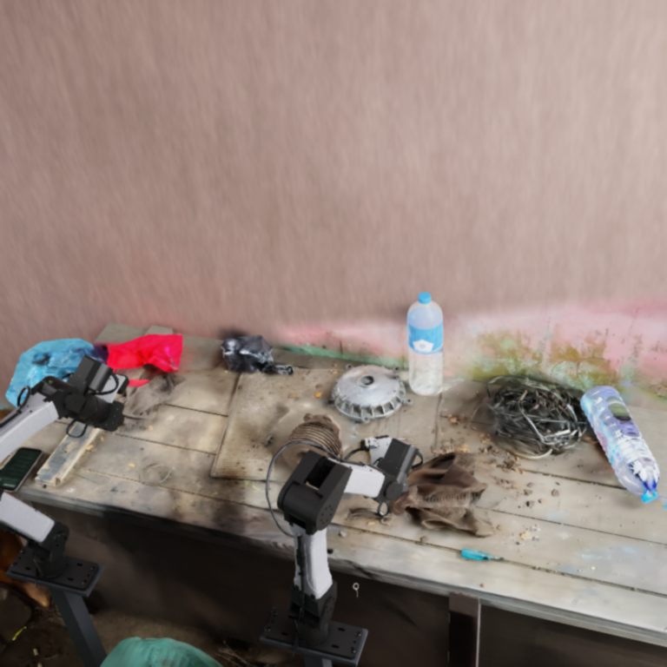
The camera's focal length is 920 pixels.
Give me the direct distance from pixel (299, 409) to the brown rag at pixel (426, 501). Use centimetres. Format: JSON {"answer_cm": 46}
Estimate the camera's range to the wooden board at pixel (53, 468). Use centimetres. Format: JSON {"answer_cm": 229}
distance camera the black cable coil at pixel (540, 424)
Use centimetres. Format: JSON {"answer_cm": 229}
Depth-wise, the brown rag at pixel (426, 501) or the black plastic bag at pixel (244, 360): which comes first? Format: JSON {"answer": "brown rag"}
Give the depth of the grey metal finned cover at pixel (346, 386) relative to the camera. Use centimetres. Format: JSON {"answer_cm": 240}
distance from the clear water bottle at pixel (430, 346) to the black plastic bag at pixel (244, 360) (centimetres)? Format: JSON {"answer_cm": 53}
How far back from the lens is pixel (144, 642) (centimetres)? Format: JSON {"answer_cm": 212}
What's farther from the viewpoint: pixel (299, 409) or pixel (477, 559)? Format: JSON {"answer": "pixel (299, 409)"}
